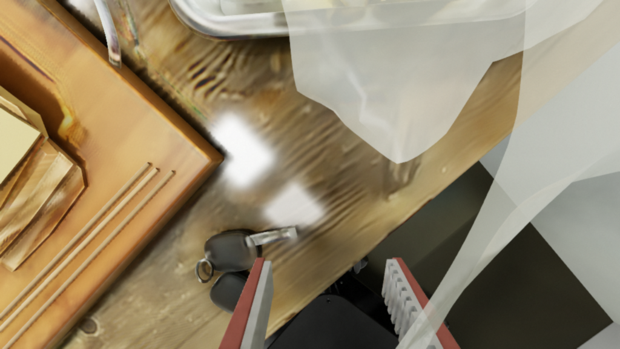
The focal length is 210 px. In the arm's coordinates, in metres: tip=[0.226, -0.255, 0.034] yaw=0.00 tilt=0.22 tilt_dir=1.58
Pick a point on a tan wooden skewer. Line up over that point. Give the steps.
Tan wooden skewer: pixel (103, 223)
Going straight down, the gripper lands at: (322, 236)
Offset right in the image ≈ -0.119 m
Offset up in the image ≈ 0.016 m
Image right, in the arm's axes = (cos(yaw), sin(yaw)) = (cos(0.00), sin(0.00)) = (1.000, 0.000)
Image up, in the arm's axes = (-sin(yaw), cos(yaw)) = (0.000, 1.000)
Move = offset right × image right + offset up × image up = -0.119 × (1.000, 0.000) + 0.016 × (0.000, 1.000) = (-0.119, 0.016) m
New position = tip + move = (0.226, -0.255) + (-0.119, 0.016) = (0.107, -0.239) m
Distance to move = √((-0.119)² + 0.016²) = 0.120 m
Lined up already (within 0.02 m)? 0.120 ≥ 0.02, so no
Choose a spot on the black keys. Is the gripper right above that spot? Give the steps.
Black keys: pixel (227, 257)
Going straight down, the gripper lands at: (322, 236)
Offset right in the image ≈ -0.059 m
Offset up in the image ≈ -0.010 m
Image right, in the arm's axes = (cos(yaw), sin(yaw)) = (cos(0.00), sin(0.00)) = (1.000, 0.000)
Image up, in the arm's axes = (-sin(yaw), cos(yaw)) = (0.000, 1.000)
Move = offset right × image right + offset up × image up = -0.059 × (1.000, 0.000) + (-0.010) × (0.000, 1.000) = (-0.059, -0.010) m
New position = tip + move = (0.226, -0.255) + (-0.059, -0.010) = (0.167, -0.265) m
Distance to move = √((-0.059)² + (-0.010)²) = 0.060 m
Lined up (within 0.02 m)? 0.060 ≥ 0.02, so no
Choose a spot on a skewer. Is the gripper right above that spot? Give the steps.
Skewer: pixel (96, 252)
Going straight down, the gripper lands at: (322, 236)
Offset right in the image ≈ -0.125 m
Offset up in the image ≈ 0.000 m
Image right, in the arm's axes = (cos(yaw), sin(yaw)) = (cos(0.00), sin(0.00)) = (1.000, 0.000)
Image up, in the arm's axes = (-sin(yaw), cos(yaw)) = (0.000, 1.000)
Move = offset right × image right + offset up × image up = -0.125 × (1.000, 0.000) + 0.000 × (0.000, 1.000) = (-0.125, 0.000) m
New position = tip + move = (0.226, -0.255) + (-0.125, 0.000) = (0.101, -0.255) m
Distance to move = √((-0.125)² + 0.000²) = 0.125 m
Lined up (within 0.02 m)? 0.125 ≥ 0.02, so no
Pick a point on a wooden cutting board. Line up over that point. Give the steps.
Wooden cutting board: pixel (81, 70)
Going straight down, the gripper lands at: (322, 236)
Offset right in the image ≈ -0.123 m
Offset up in the image ≈ 0.094 m
Image right, in the arm's axes = (cos(yaw), sin(yaw)) = (cos(0.00), sin(0.00)) = (1.000, 0.000)
Image up, in the arm's axes = (-sin(yaw), cos(yaw)) = (0.000, 1.000)
Move = offset right × image right + offset up × image up = -0.123 × (1.000, 0.000) + 0.094 × (0.000, 1.000) = (-0.123, 0.094) m
New position = tip + move = (0.226, -0.255) + (-0.123, 0.094) = (0.103, -0.161) m
Distance to move = √((-0.123)² + 0.094²) = 0.155 m
Lined up already (within 0.02 m)? 0.155 ≥ 0.02, so no
